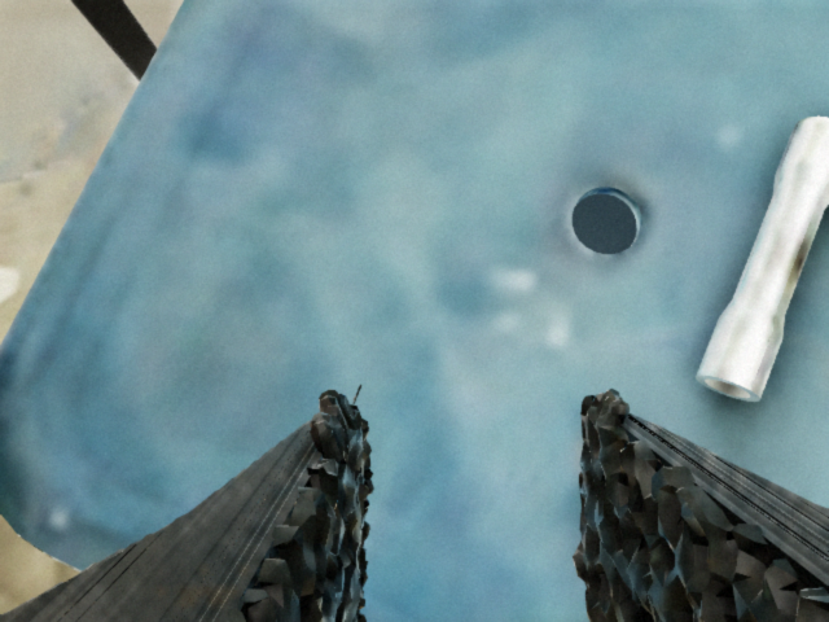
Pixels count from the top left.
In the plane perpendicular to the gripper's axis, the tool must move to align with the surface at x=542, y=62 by 3 cm right and 2 cm up.
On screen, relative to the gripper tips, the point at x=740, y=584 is lower.
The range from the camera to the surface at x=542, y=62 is 22 cm.
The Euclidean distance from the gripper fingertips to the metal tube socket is 14 cm.
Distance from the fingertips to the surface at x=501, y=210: 13 cm.
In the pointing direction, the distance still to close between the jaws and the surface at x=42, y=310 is 11 cm.
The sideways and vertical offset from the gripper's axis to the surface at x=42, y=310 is 10 cm left and 4 cm down.
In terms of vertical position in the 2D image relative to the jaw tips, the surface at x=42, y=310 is further up.
